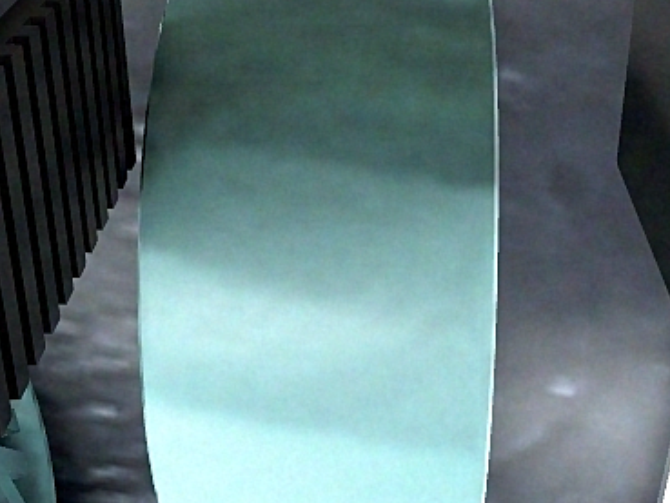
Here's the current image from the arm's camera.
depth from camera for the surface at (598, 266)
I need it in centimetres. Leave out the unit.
17.4

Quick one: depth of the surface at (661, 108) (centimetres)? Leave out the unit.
9.5

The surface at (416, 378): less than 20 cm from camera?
yep

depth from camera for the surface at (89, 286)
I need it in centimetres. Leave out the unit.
18.0

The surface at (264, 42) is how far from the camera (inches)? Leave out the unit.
4.4

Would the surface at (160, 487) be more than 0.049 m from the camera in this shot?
yep

